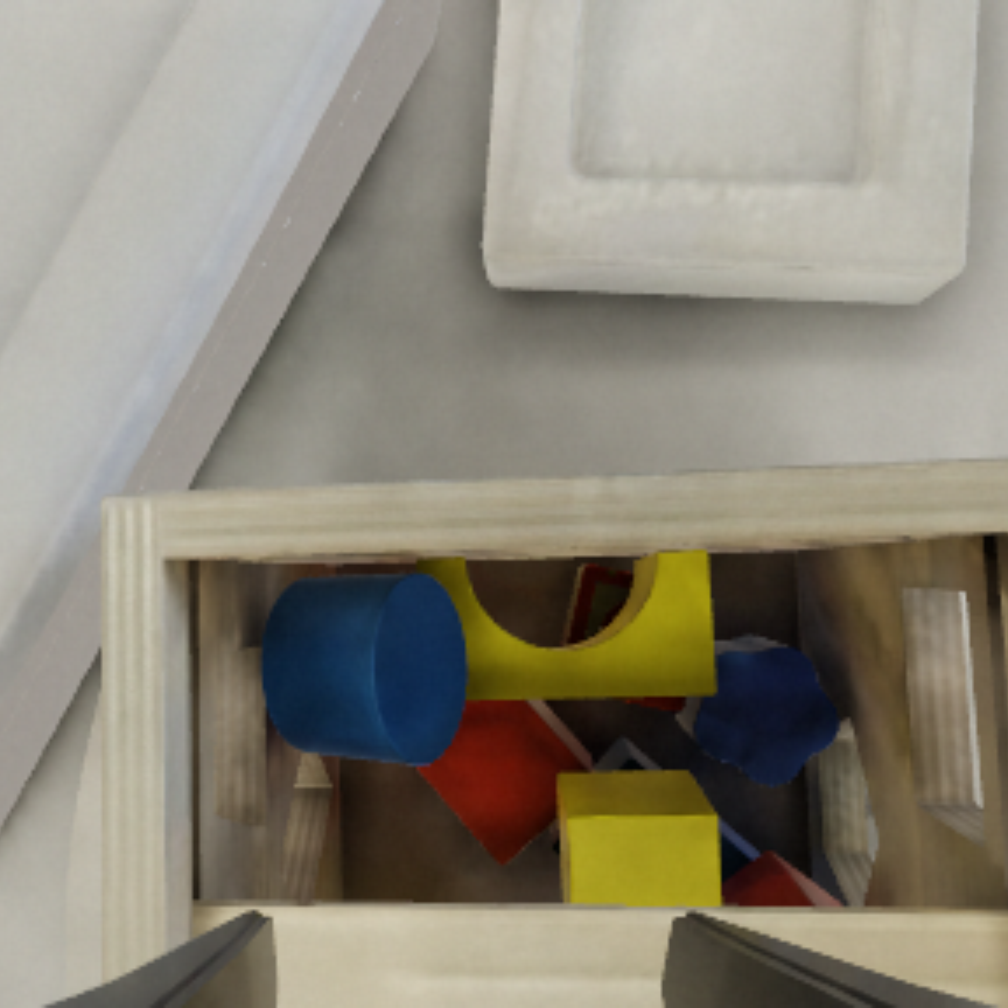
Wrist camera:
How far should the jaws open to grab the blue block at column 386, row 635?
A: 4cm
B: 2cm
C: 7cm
A: 4cm

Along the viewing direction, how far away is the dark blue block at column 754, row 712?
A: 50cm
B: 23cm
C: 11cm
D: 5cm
B: 23cm

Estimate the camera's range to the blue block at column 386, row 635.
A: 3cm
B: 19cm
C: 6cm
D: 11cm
B: 19cm

